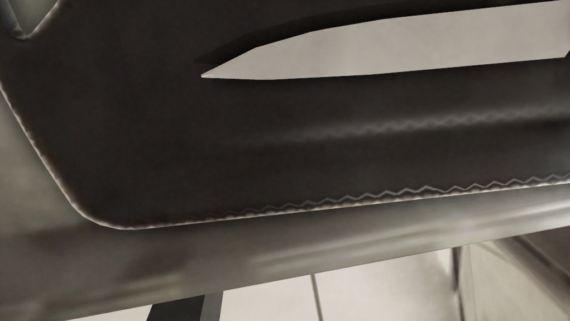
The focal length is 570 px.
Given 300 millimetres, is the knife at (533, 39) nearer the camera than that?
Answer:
yep
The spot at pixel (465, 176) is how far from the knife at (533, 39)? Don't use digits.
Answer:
forty-four millimetres
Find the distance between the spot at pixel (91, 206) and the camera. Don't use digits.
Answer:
one hundred seventy-three millimetres
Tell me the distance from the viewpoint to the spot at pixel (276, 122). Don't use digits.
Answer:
one hundred sixty-nine millimetres
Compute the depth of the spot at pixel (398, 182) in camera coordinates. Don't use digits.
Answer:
one hundred seventy-five millimetres
